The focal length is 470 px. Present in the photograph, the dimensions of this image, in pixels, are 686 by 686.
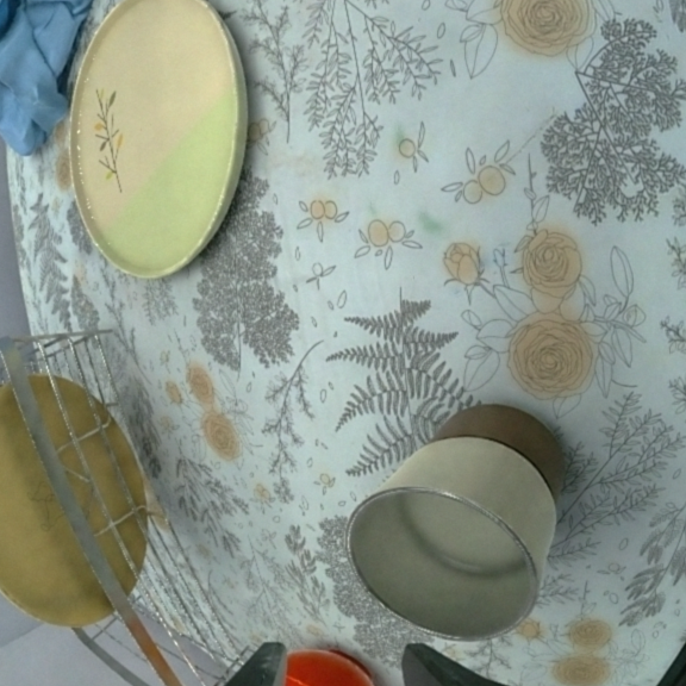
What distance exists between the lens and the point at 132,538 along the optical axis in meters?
0.371

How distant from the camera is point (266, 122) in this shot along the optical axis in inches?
9.26

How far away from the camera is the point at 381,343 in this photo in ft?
0.782

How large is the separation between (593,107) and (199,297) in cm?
25.6

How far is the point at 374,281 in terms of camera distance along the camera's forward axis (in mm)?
230

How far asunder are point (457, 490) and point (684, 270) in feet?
0.403

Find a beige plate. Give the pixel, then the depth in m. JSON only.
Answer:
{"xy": [123, 162], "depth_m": 0.301}

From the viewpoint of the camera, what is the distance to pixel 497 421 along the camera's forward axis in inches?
7.48

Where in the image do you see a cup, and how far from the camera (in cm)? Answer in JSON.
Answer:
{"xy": [442, 544], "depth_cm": 20.7}

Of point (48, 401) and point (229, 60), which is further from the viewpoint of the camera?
point (48, 401)

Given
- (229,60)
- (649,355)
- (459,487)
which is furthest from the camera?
(229,60)

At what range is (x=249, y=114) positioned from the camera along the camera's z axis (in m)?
0.240

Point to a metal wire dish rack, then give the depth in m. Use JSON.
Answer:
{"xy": [63, 492], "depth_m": 0.292}

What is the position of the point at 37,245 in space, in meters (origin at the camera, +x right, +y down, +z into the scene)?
(-0.340, -0.104, 0.440)

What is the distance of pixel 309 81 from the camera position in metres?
0.214

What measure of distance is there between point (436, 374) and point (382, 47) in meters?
0.159

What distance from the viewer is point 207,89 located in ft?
0.787

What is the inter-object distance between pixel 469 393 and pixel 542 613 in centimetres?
14.7

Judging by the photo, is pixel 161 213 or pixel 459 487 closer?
pixel 459 487

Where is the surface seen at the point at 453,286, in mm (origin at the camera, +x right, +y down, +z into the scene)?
(50, -25, 209)
